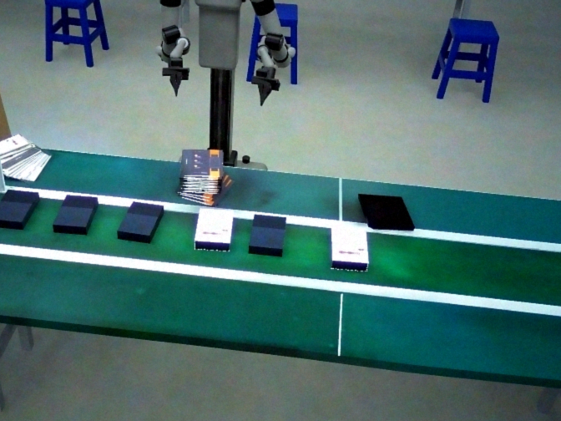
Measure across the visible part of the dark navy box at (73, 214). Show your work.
Actual size ≈ 11.6 cm
Edge pixels: (57, 213), (94, 216)
Apparent size = √((94 - 57)² + (216 - 213)²) = 37 px
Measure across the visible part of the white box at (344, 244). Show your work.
Actual size ≈ 11.6 cm
Edge pixels: (330, 246), (366, 243)
Apparent size = √((366 - 330)² + (246 - 243)²) = 36 px
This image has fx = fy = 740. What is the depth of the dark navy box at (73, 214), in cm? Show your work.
Depth = focal length × actual size / apparent size = 740 × 11.6 / 37 = 232.0 cm
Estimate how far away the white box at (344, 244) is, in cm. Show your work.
Depth = focal length × actual size / apparent size = 740 × 11.6 / 36 = 238.4 cm
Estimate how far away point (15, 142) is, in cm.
271.3
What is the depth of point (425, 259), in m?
2.336
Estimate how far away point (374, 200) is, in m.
2.570
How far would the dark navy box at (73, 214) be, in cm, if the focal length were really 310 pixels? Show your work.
Depth = focal length × actual size / apparent size = 310 × 11.6 / 37 = 97.2 cm
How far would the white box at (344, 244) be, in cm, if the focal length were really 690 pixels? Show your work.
Depth = focal length × actual size / apparent size = 690 × 11.6 / 36 = 222.3 cm
